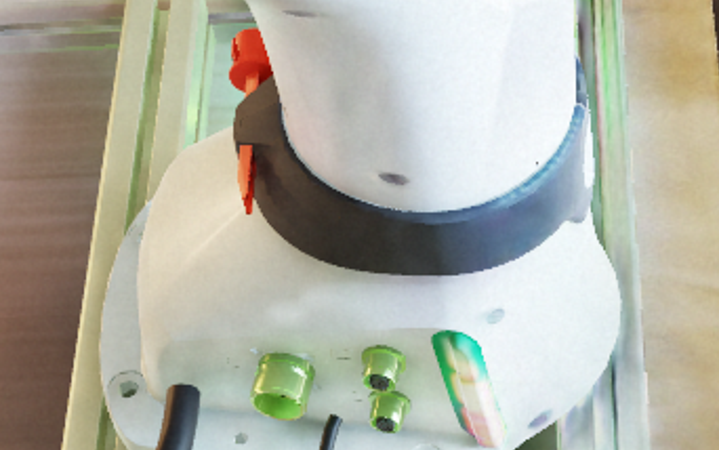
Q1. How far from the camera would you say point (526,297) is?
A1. roughly 684 mm

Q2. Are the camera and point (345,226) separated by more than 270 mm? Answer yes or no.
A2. yes

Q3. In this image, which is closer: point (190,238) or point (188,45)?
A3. point (190,238)

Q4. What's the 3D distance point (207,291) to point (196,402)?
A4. roughly 46 mm

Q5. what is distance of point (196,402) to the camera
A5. roughly 716 mm

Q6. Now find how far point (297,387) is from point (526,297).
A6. roughly 96 mm

